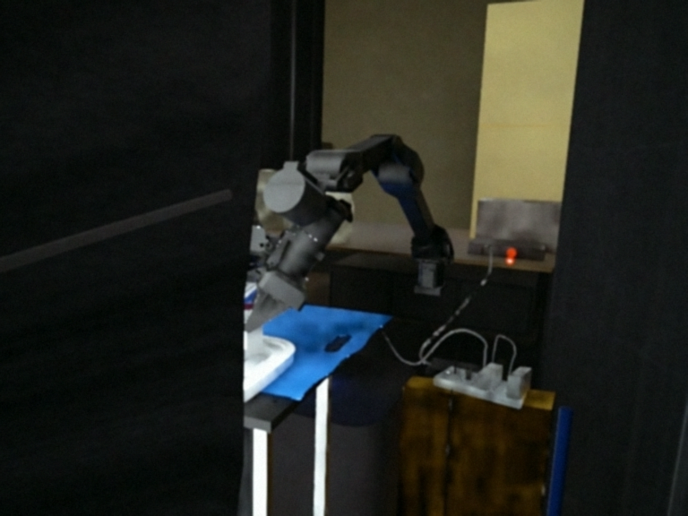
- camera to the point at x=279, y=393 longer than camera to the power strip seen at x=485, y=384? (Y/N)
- N
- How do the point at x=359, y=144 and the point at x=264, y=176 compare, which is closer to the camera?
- The point at x=359, y=144
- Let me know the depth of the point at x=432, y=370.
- Approximately 145 cm
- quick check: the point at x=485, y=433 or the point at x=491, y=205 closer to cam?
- The point at x=485, y=433
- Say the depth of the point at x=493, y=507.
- Approximately 131 cm
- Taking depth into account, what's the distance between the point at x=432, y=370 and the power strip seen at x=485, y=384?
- Approximately 21 cm
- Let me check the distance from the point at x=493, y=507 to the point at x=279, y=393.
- Approximately 94 cm
